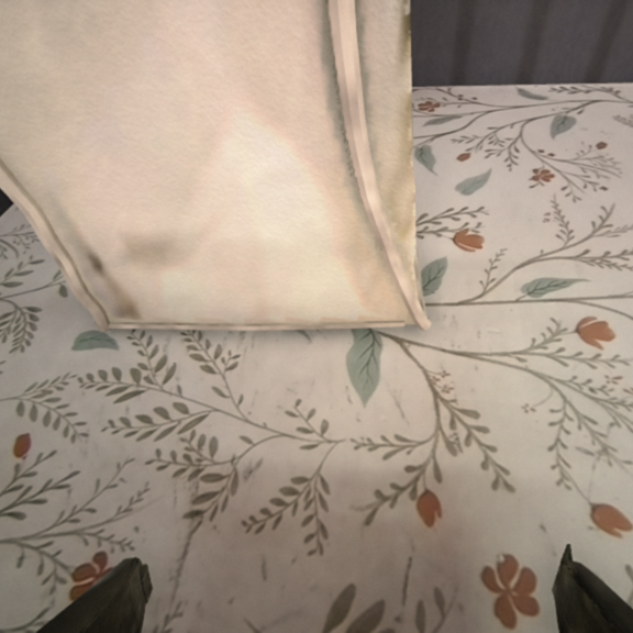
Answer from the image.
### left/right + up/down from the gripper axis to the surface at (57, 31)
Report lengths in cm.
left by 7.5, up by 11.6

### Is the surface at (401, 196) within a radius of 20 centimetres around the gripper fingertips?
Yes.

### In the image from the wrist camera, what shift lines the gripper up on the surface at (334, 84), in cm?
left by 0.6, up by 10.4

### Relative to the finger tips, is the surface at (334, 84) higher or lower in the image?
Higher.

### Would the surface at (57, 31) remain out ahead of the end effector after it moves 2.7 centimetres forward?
Yes.

